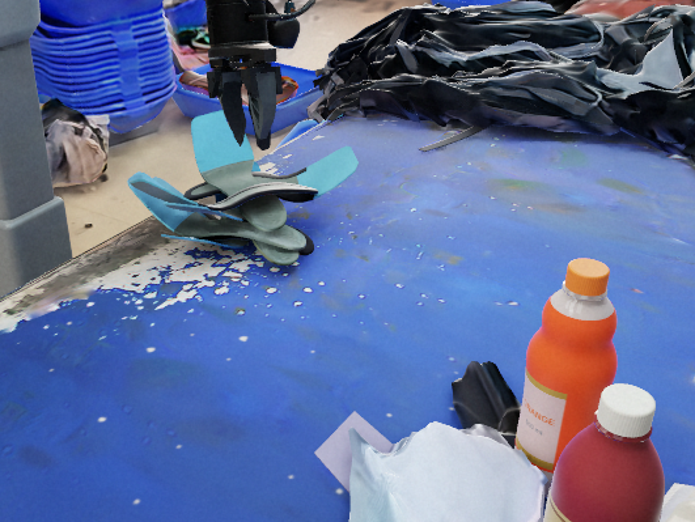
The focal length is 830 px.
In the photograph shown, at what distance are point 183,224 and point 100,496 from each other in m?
0.43

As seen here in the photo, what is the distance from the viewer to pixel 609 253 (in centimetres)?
108.5

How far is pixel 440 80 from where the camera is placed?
1467mm

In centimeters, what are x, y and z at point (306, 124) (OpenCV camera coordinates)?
(-14.1, -47.2, 288.3)

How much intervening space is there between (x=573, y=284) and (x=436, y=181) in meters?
0.68

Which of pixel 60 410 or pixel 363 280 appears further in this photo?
pixel 363 280

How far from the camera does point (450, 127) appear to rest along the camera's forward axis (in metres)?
1.49

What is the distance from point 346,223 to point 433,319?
0.26 m

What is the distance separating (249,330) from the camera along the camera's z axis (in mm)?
910

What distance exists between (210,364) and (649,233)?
0.64m

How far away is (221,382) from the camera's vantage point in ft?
2.71

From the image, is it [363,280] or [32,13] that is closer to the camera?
[363,280]

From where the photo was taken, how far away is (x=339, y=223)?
3.758ft

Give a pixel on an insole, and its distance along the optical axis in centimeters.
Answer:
[245, 198], 99.7 centimeters

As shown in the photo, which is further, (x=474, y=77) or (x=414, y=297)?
(x=474, y=77)

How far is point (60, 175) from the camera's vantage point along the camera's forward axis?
274.5 cm

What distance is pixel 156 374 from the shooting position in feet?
2.74

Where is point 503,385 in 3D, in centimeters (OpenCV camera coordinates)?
(14.8, 11.8, 79.5)
